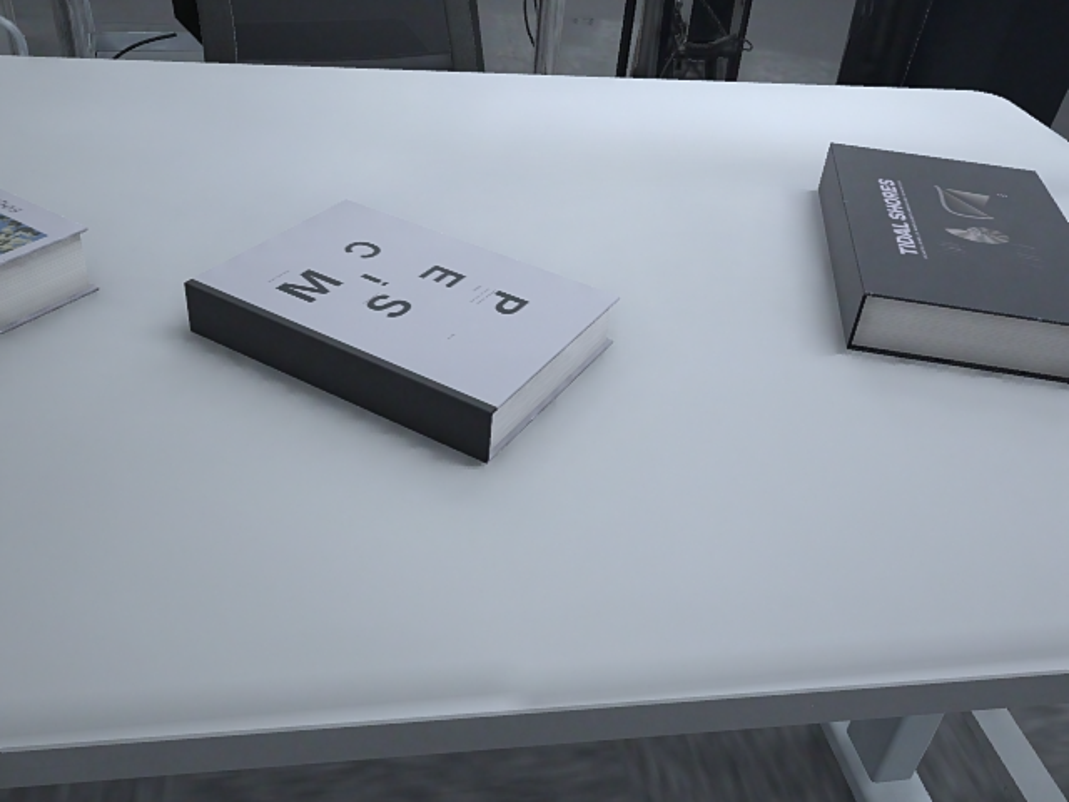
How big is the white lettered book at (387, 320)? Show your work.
Real size ≈ 22.5 cm
Endpoints: (223, 262), (568, 385)
Size in the image = √((568 - 223)² + (385 - 262)²) = 366 px
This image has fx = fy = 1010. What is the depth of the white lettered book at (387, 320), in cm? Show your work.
Distance = focal length · real size / size in the image = 1010 · 22.5 / 366 = 62.1 cm
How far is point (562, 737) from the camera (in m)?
0.430
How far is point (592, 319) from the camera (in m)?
0.605
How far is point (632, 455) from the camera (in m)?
0.559
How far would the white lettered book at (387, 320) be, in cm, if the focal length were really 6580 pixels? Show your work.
Distance = focal length · real size / size in the image = 6580 · 22.5 / 366 = 404.5 cm
